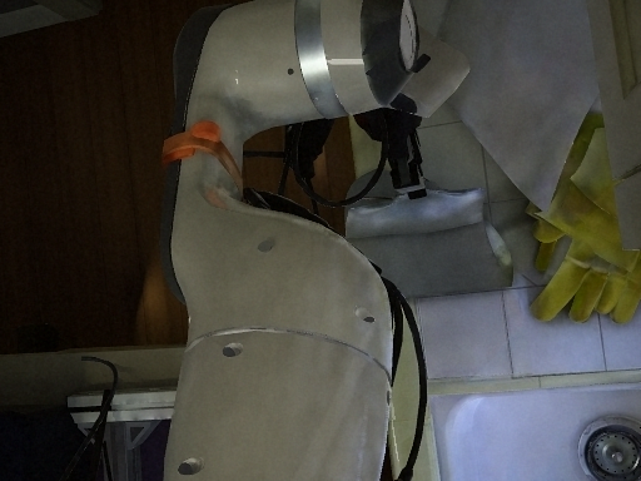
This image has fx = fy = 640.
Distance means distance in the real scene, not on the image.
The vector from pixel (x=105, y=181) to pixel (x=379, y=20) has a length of 172.2 cm.
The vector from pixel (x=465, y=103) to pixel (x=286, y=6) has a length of 38.8 cm.
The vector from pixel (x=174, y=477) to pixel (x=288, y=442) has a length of 5.5 cm.
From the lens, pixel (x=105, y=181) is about 200.1 cm away.
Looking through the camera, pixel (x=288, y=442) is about 26.7 cm away.
